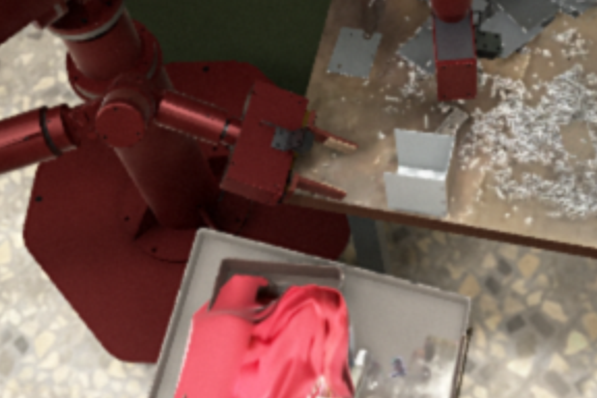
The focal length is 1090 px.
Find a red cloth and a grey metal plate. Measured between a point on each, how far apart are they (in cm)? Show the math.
Red cloth: pixel (235, 359), depth ~ 137.5 cm
Grey metal plate: pixel (347, 52), depth ~ 151.3 cm
Difference across the image ~ 42.2 cm
Depth difference = 151.3 - 137.5 = 13.8 cm
Straight-line distance = sqrt(difference across the image**2 + depth difference**2) = sqrt(42.2**2 + 13.8**2) = 44.4 cm
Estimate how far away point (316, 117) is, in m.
1.408
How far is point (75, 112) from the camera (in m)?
1.334
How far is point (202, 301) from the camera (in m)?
1.541
